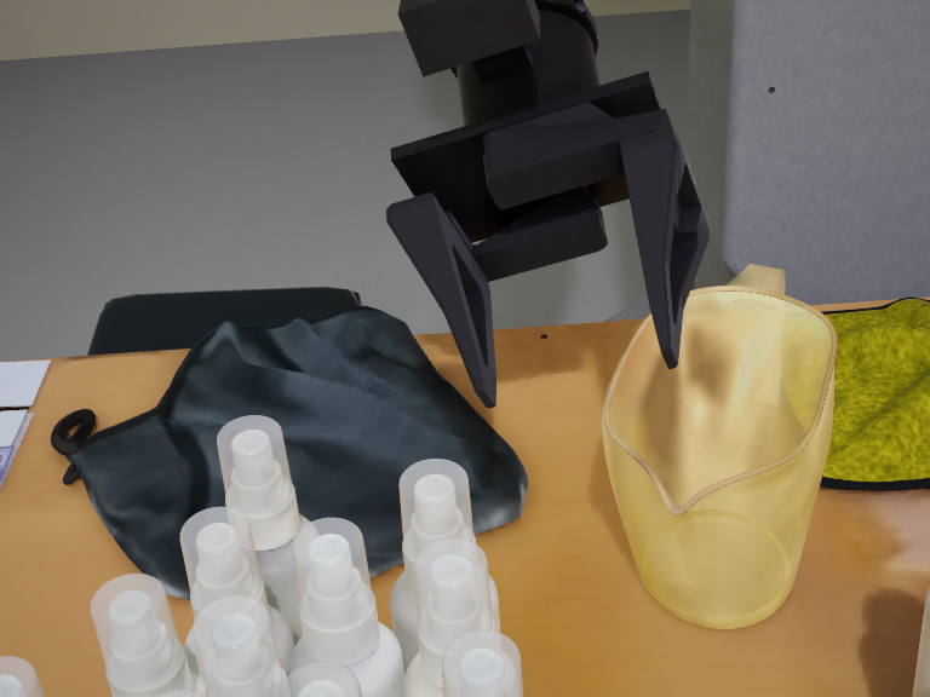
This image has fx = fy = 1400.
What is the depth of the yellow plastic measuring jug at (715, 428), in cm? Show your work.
True size ≈ 15.3 cm
Edges: (681, 619), (745, 268)
Size in the image = sqrt((745 - 681)^2 + (619 - 268)^2) = 357 px
Depth = focal length * true size / size in the image = 1400 * 15.3 / 357 = 60.0 cm
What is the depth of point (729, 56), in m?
0.830
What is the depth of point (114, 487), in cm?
68.1
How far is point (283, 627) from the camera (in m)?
0.462
